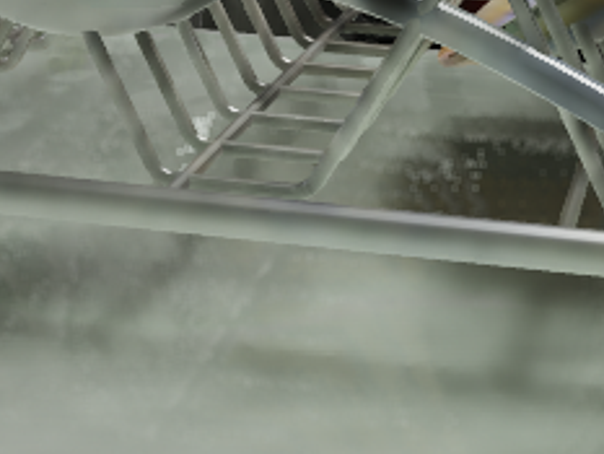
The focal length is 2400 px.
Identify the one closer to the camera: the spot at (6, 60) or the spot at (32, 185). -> the spot at (32, 185)
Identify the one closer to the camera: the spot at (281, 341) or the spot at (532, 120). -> the spot at (281, 341)
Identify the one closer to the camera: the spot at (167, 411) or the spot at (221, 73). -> the spot at (167, 411)
